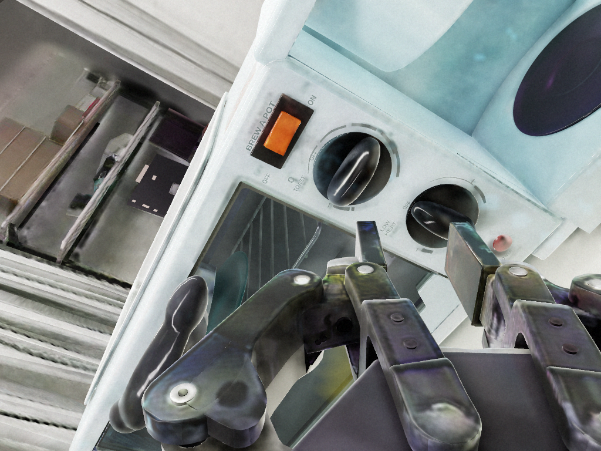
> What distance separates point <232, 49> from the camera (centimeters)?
117.6 centimeters
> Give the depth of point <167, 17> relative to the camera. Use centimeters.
113.3 centimeters
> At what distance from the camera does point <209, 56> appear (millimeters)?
1234 millimeters
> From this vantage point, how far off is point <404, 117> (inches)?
8.4 inches
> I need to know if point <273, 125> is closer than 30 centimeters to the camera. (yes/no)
yes
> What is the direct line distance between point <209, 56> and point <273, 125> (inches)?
45.7 inches
